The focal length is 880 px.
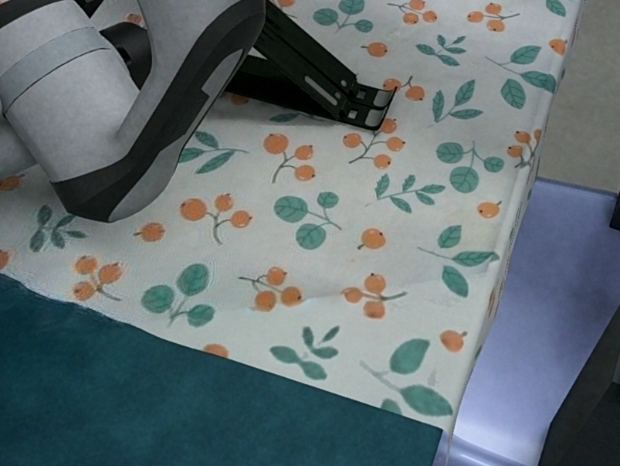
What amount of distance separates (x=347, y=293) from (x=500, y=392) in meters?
0.459

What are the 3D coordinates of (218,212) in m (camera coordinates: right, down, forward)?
(-0.094, -0.021, 0.899)

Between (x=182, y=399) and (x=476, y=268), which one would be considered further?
(x=476, y=268)

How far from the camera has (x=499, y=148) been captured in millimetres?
957

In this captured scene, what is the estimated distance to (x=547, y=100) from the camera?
39.53 inches

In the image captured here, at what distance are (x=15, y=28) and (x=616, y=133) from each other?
1602 mm

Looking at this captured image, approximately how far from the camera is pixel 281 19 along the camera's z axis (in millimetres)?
955

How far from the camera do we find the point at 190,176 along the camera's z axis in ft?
3.038

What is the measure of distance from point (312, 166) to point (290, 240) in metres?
0.099

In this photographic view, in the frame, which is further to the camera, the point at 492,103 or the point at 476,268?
the point at 492,103

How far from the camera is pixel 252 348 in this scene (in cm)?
80.8

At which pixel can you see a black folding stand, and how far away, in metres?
(313, 72), 0.959 metres

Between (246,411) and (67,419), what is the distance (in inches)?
6.11

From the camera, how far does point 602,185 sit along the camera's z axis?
6.146 feet

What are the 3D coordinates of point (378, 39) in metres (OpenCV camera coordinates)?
(0.082, -0.231, 1.055)

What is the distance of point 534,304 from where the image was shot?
4.248 feet

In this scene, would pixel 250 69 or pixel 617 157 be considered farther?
pixel 617 157

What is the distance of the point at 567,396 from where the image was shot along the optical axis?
1094 millimetres
